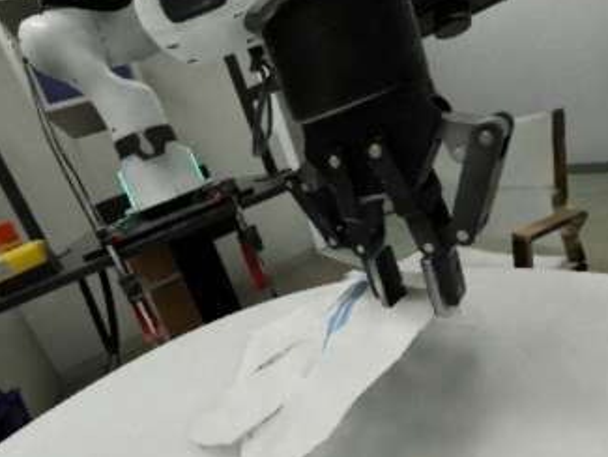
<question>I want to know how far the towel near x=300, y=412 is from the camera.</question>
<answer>18.2 cm</answer>
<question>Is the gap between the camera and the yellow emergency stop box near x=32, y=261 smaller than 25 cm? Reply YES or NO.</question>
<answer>NO</answer>
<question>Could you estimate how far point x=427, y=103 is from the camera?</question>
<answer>15.3 cm</answer>
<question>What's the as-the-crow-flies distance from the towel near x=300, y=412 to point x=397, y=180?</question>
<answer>12.7 cm</answer>
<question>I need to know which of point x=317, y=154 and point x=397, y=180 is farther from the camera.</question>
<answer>Point x=317, y=154</answer>
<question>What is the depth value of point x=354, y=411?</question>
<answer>29.3 cm</answer>
